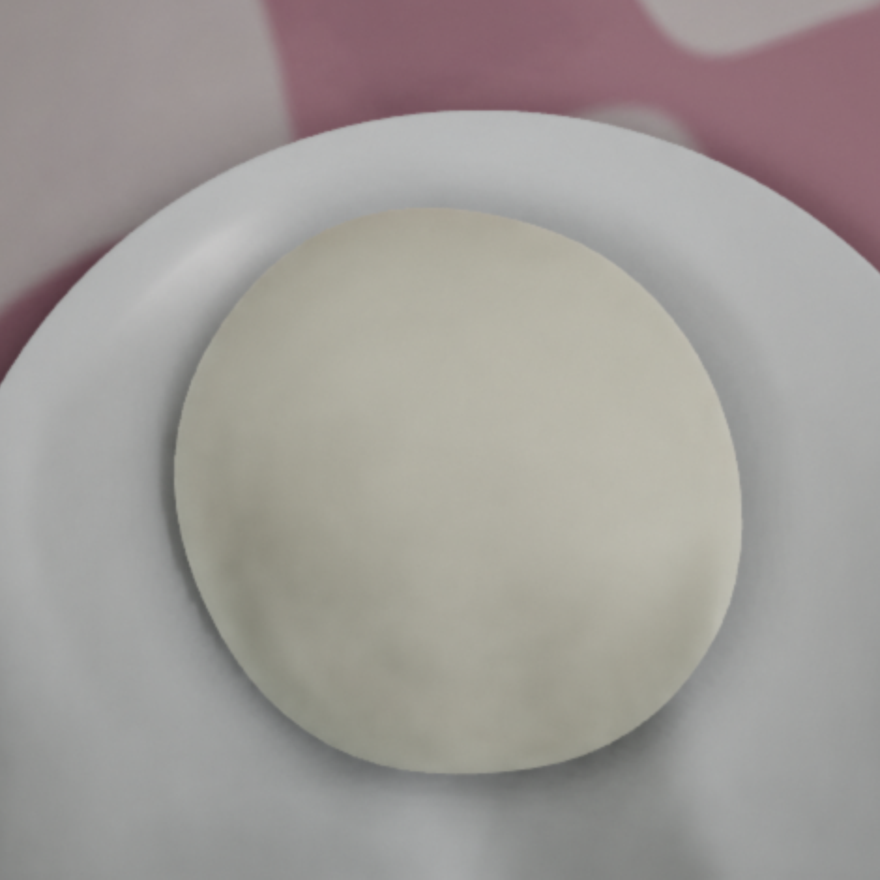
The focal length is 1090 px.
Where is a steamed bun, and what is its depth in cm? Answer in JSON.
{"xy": [362, 517], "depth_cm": 13.5}
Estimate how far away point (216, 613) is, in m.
0.15
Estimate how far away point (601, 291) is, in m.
0.15
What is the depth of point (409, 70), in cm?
21.2
